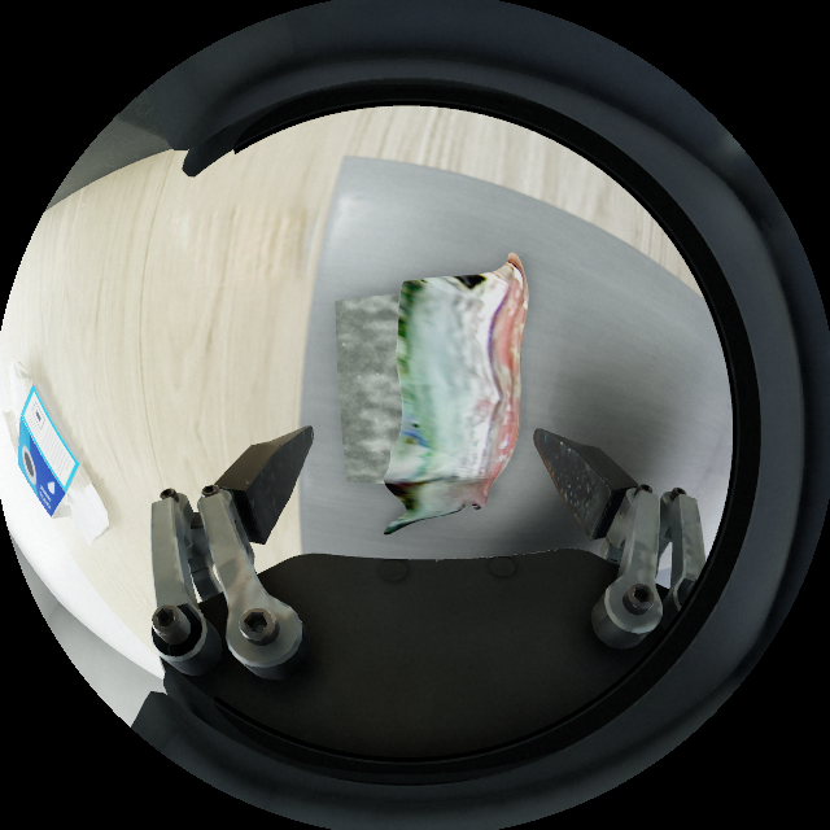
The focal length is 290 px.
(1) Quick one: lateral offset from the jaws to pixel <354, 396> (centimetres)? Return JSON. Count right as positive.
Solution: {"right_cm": -3.5}
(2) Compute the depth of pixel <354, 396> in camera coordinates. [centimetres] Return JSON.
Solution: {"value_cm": 14.7}
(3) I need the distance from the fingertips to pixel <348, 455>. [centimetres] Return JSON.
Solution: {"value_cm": 5.2}
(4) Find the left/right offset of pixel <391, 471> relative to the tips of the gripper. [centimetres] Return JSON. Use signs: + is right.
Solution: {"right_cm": -1.8}
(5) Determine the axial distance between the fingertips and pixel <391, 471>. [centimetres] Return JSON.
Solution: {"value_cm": 1.0}
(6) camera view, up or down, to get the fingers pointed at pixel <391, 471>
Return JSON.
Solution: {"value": "down"}
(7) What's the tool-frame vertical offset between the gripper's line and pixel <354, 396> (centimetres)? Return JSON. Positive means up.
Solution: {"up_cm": 0.9}
